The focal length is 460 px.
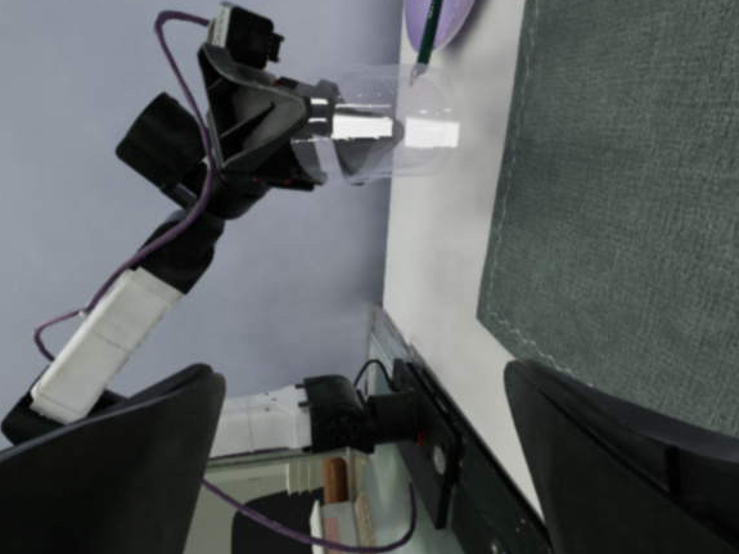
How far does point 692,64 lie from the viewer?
0.765 feet

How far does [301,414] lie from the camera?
51.7cm

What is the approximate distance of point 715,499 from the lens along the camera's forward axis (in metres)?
0.07

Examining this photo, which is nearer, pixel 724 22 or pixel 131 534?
pixel 131 534

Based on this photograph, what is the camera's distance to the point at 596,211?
11.74 inches

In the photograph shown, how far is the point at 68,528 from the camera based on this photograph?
0.246ft

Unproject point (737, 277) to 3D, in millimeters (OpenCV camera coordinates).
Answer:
(173, 0, 213)

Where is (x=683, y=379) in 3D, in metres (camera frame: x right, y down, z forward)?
(0.167, 0.055, 0.241)

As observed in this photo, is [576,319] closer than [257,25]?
Yes

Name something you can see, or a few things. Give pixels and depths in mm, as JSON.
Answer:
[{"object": "clear glass", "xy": [402, 118], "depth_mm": 258}]

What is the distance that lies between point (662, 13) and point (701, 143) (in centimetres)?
7.9

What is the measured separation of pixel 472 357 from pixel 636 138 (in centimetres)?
27.4

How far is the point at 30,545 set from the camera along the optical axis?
67mm

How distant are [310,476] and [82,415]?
102.1 cm

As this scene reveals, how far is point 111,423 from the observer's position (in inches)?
3.41

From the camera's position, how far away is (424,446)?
56.5 centimetres

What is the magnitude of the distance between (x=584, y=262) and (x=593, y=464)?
0.24m

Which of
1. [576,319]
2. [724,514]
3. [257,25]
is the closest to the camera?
[724,514]
